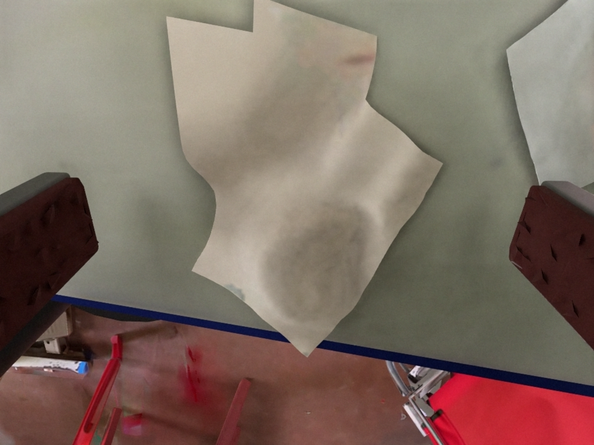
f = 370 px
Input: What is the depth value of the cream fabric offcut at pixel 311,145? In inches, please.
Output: The camera is 3.8 inches from the cream fabric offcut at pixel 311,145.
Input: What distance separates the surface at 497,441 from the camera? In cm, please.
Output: 85.6 centimetres.
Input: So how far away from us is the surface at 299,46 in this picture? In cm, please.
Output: Around 8.2 centimetres.
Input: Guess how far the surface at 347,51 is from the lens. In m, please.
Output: About 0.086 metres from the camera.
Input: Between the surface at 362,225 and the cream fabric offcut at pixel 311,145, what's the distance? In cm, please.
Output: Estimated: 2.7 centimetres.
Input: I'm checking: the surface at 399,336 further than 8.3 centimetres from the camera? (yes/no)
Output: yes
